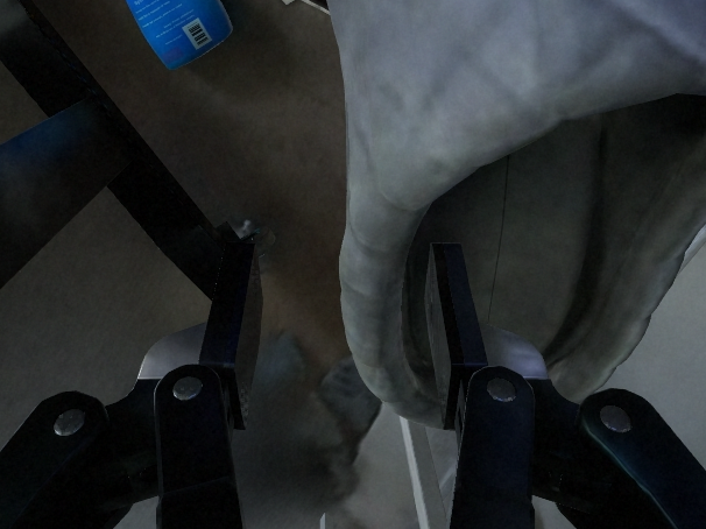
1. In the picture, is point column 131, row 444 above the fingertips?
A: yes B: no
B: no
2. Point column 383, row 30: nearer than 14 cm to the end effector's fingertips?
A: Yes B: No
A: Yes
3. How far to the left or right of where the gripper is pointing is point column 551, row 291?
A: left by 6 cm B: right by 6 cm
B: right by 6 cm
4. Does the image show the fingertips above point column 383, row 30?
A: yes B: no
B: no
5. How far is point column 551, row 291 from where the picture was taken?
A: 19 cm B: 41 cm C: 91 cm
A: 19 cm
